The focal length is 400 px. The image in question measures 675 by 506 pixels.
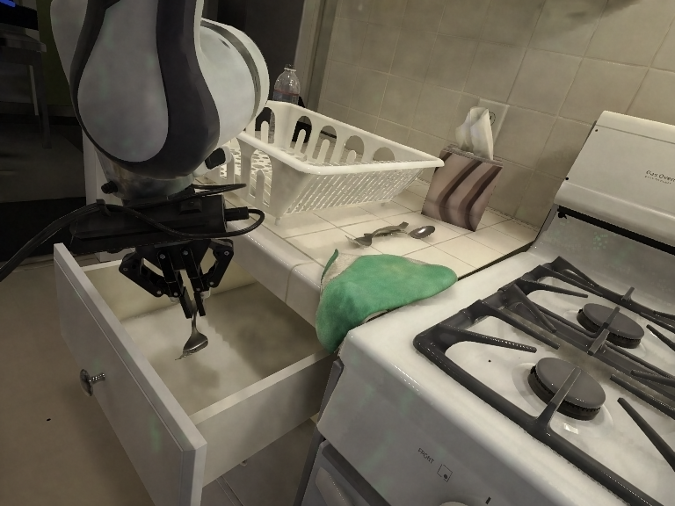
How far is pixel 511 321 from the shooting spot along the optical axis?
44.5 centimetres

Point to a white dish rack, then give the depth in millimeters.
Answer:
(289, 178), 531 millimeters

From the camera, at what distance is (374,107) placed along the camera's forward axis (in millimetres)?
1107

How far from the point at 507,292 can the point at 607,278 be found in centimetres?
30.4

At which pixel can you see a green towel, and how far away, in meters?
[396, 284], 0.482 meters

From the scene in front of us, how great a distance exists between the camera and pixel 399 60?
102.9 centimetres

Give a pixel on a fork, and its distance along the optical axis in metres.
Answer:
(197,344), 0.465 metres

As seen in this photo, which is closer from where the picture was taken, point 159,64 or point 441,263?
point 159,64

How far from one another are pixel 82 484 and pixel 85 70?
122.6cm

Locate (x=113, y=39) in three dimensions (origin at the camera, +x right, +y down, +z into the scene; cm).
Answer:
(-13.3, -12.7, 23.9)

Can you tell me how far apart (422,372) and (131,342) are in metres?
0.29

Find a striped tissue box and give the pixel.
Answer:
[459,198]

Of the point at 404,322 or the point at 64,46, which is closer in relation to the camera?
the point at 64,46

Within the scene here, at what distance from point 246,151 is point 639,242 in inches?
26.35

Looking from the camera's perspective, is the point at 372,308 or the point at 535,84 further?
the point at 535,84

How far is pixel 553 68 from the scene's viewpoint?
0.80 metres

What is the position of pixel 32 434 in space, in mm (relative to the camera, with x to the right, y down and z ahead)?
(-889, 528, 1167)

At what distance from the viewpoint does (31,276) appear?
1795mm

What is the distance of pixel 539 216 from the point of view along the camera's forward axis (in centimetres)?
86.8

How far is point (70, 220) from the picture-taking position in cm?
32.9

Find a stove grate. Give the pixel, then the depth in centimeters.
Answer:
[518, 300], 51.8 centimeters

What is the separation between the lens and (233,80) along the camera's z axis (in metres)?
0.31
